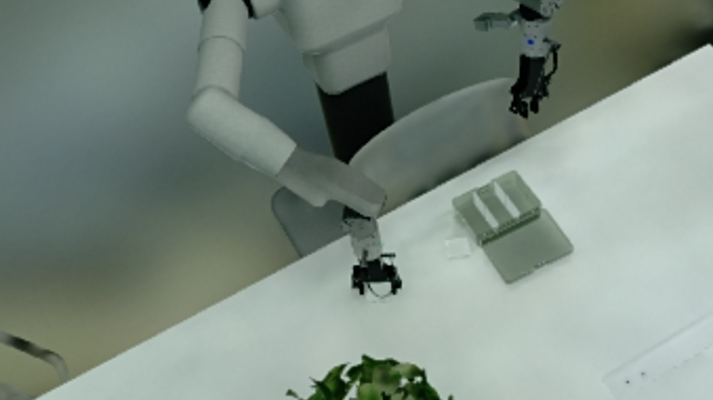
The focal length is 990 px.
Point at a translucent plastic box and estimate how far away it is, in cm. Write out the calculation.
Pixel: (526, 247)
Endpoints: (481, 249), (542, 203)
Size in the image = sqrt((542 - 481)**2 + (249 - 203)**2) = 76 px
True size ~ 16.5 cm
Distance = focal length * true size / size in the image = 990 * 16.5 / 76 = 214.9 cm
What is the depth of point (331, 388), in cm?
159.4
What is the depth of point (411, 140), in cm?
214.5
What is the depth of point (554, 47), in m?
1.806
